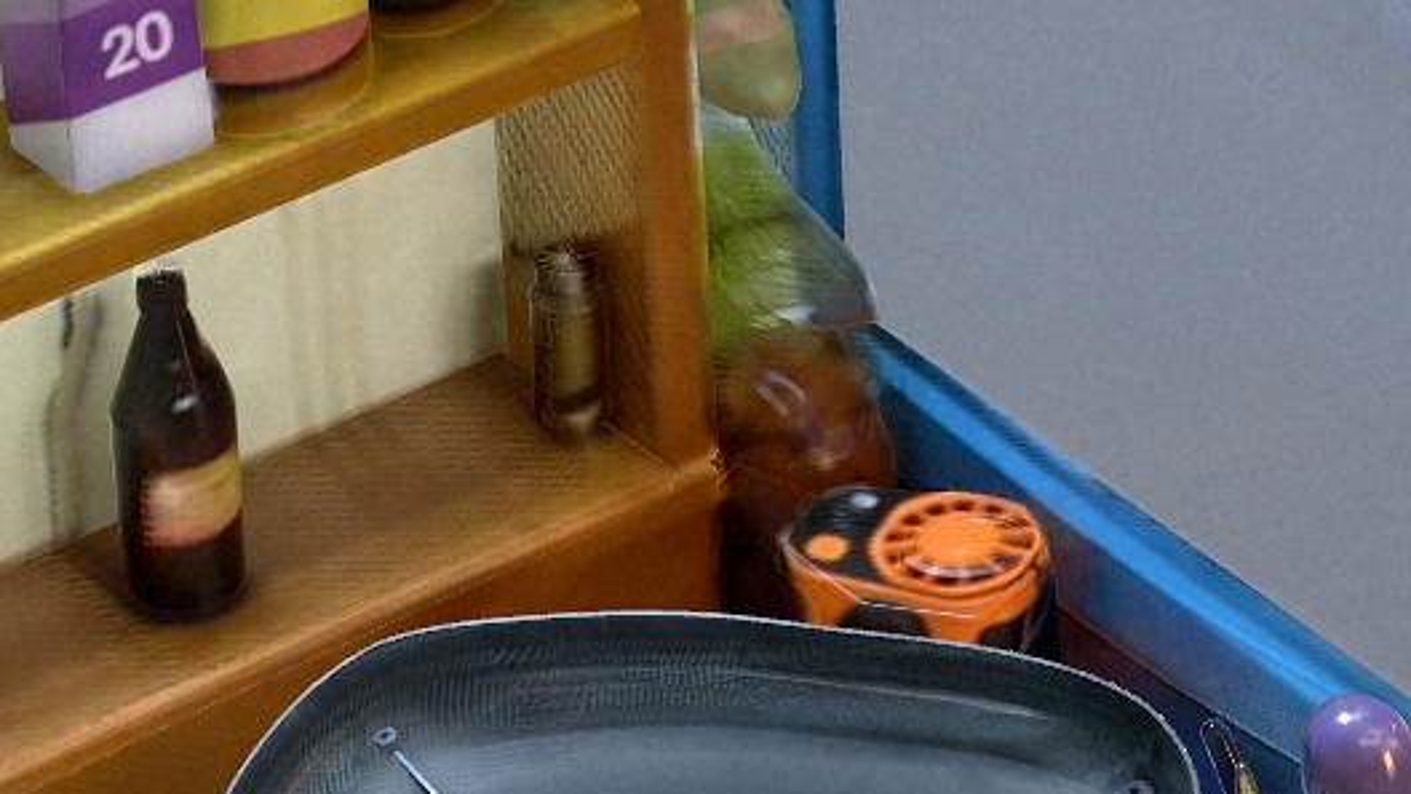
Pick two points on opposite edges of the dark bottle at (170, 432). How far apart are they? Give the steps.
Physical span ≈ 4.1 cm
Edges: (109, 437), (237, 428)
Span in the image = sqrt((237 - 109)^2 + (437 - 428)^2) = 128 px
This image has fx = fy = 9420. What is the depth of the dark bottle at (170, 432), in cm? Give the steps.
Depth = focal length * physical span / span in the image = 9420 * 4.1 / 128 = 301.7 cm
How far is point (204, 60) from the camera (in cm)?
293.7
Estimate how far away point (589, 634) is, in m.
2.806
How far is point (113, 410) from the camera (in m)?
3.024
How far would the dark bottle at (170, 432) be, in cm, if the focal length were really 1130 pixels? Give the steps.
Depth = focal length * physical span / span in the image = 1130 * 4.1 / 128 = 36.2 cm
